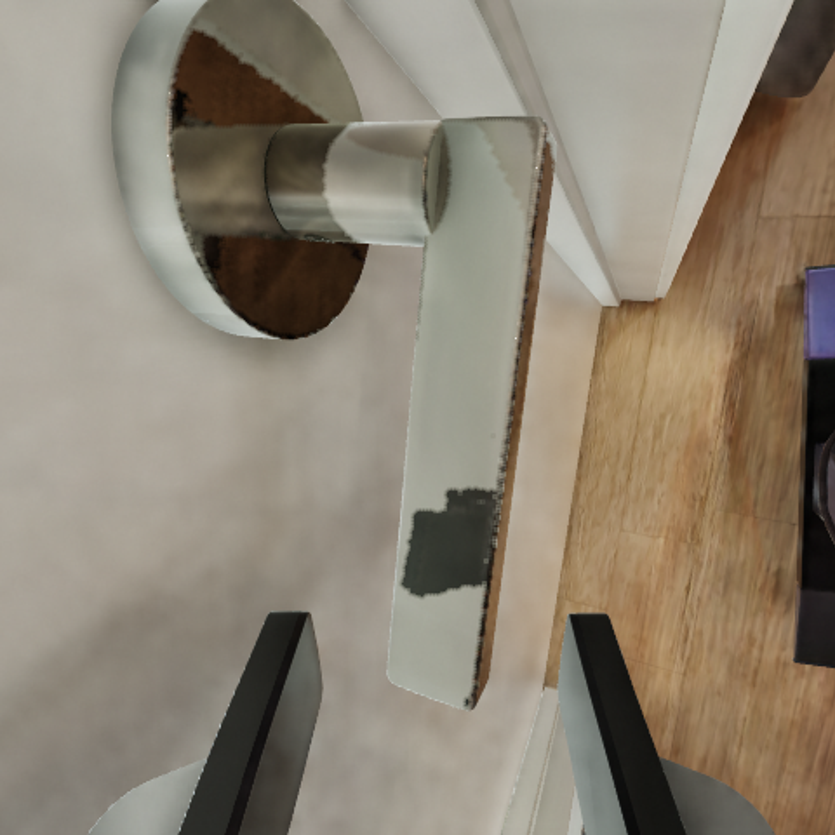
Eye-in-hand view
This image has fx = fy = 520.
Where does pixel (75, 103) sit, left or right, with respect to the gripper? Return JSON.

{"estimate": "left"}

Robot, how far up or down in your own frame do you need to shift to line up with pixel (75, 103) in centimeters? Return JSON. Count up as positive.

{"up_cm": 8.9}

Quick check: fingertips to pixel (280, 327), along the approach axis, how far in centimeters? Return JSON.

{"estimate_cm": 4.2}

what sideways move puts the gripper in line with pixel (470, 606) in centimeters? Return JSON. Positive means left.

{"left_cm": -0.6}

